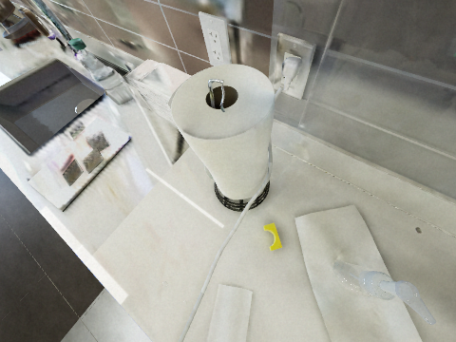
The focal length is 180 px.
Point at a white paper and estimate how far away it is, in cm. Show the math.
Position in the image: (235, 327)
Edge pixels: (212, 312), (248, 319)
Size in pixels = √((248 − 212)² + (319 − 312)²) = 37 px
Actual size ≈ 8.4 cm
Distance = focal length × actual size / size in pixels = 180 × 8.4 / 37 = 40.9 cm
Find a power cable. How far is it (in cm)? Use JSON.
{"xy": [230, 235], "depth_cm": 39.2}
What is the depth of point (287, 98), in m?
0.420
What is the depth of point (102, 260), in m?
0.481
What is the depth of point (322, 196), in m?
0.508
